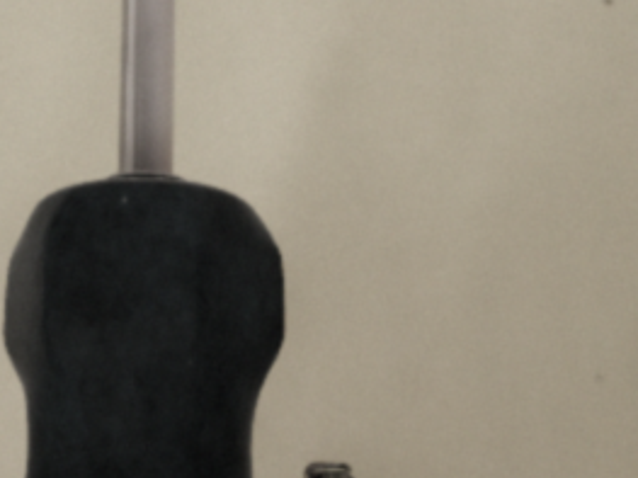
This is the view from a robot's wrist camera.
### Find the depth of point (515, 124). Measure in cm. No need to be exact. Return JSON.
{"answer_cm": 18}

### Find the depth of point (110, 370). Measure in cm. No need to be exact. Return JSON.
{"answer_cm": 9}

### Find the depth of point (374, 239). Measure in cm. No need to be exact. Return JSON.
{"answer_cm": 17}

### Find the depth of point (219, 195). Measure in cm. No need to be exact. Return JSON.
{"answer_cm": 10}

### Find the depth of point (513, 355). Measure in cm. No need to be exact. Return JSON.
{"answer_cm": 17}

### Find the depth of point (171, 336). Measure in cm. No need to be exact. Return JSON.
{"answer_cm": 9}

